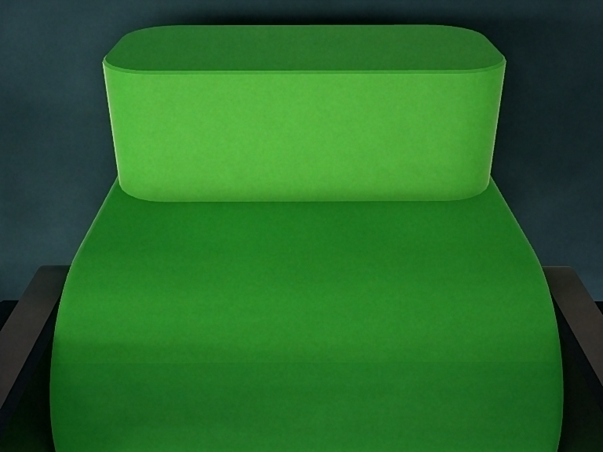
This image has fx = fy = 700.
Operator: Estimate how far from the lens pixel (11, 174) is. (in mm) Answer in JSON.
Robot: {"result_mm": 144}
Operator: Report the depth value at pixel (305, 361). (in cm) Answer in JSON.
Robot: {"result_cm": 8.5}
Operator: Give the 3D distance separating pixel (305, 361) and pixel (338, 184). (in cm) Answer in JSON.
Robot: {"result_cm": 3.1}
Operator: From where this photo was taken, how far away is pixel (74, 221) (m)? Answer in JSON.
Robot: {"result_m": 0.149}
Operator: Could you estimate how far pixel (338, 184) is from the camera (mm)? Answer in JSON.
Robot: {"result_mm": 106}
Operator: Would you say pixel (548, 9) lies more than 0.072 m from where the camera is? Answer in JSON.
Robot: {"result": true}
